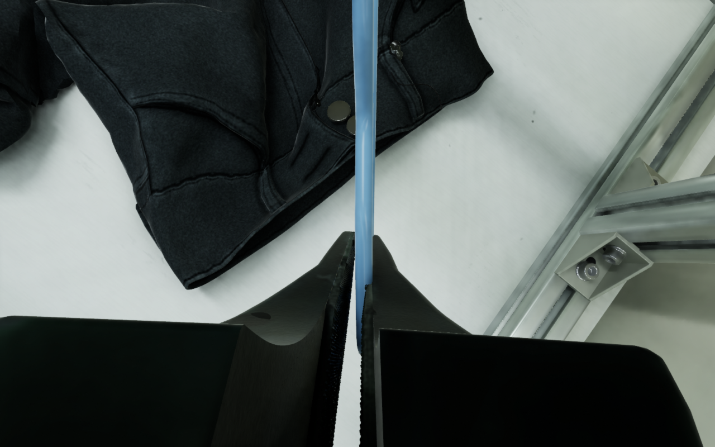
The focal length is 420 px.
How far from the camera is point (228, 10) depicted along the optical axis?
0.309 metres

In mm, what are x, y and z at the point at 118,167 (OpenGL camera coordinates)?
(-189, 44, -330)

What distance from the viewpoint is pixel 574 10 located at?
0.395m

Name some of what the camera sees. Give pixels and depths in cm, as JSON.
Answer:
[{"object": "light blue hanger", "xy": [367, 114], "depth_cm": 9.2}]

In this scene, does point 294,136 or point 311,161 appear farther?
point 294,136

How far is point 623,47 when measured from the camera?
39.9 centimetres

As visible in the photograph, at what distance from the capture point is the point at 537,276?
0.351 metres

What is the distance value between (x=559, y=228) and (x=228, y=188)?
282mm

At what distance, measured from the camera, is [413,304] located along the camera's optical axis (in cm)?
8.5

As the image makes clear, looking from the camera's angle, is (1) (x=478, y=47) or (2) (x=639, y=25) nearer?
(1) (x=478, y=47)

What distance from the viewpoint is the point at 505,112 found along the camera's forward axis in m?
0.377

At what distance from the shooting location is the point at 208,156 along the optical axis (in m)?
0.303

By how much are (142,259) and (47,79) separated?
0.153 meters

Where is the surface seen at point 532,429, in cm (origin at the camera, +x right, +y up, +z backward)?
(1.2, -1.4, -2.8)

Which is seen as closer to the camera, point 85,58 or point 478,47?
point 85,58

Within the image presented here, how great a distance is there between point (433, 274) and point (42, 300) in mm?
306

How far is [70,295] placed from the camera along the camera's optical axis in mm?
318

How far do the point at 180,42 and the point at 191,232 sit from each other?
0.131m
